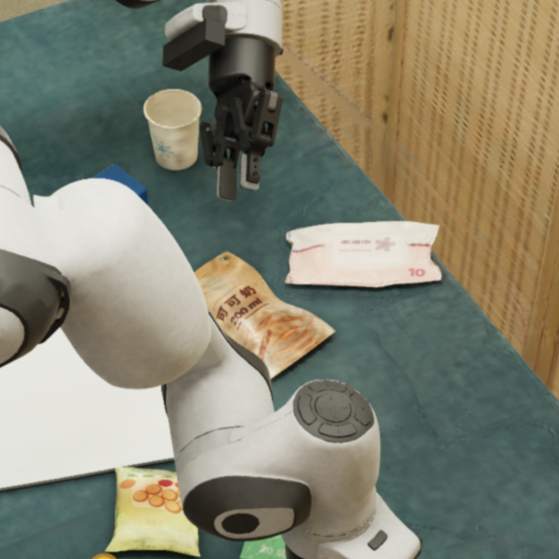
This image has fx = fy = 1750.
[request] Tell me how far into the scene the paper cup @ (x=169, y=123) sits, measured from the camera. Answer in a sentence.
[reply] Measured from the camera, the paper cup @ (x=169, y=123) is 7.4 ft away.
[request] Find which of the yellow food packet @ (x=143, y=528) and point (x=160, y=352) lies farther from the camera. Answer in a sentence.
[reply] Depth comparison of the yellow food packet @ (x=143, y=528) and point (x=160, y=352): the farther is the yellow food packet @ (x=143, y=528).
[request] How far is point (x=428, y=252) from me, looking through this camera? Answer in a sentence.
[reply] The depth of point (x=428, y=252) is 7.0 ft.
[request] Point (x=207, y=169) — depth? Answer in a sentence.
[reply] Point (x=207, y=169) has a depth from the camera of 7.3 ft.
